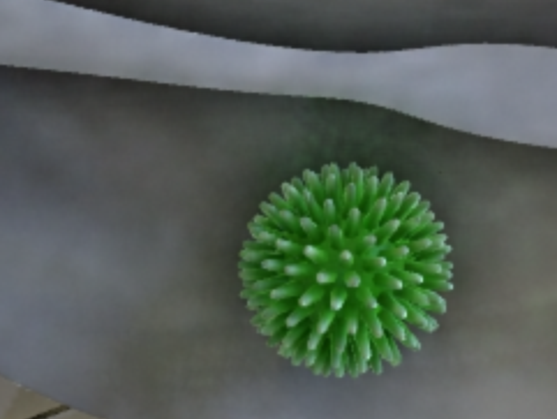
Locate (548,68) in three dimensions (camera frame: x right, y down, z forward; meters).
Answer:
(0.043, -0.022, 0.108)

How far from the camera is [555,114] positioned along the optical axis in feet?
0.364

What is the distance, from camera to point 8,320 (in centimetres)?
13.2

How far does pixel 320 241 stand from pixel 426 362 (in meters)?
0.050

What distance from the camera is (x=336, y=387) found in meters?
0.144

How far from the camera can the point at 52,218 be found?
0.131 m

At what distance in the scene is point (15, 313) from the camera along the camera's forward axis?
0.433 feet

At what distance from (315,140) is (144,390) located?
62 millimetres

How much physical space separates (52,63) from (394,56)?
5.1cm

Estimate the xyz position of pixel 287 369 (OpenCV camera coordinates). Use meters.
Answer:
(0.002, 0.034, 0.144)

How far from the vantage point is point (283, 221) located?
114mm

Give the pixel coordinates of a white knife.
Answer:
[58,33]

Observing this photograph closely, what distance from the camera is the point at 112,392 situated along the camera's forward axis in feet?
0.455

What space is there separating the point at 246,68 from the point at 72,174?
44 mm

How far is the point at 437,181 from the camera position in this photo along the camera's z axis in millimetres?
130
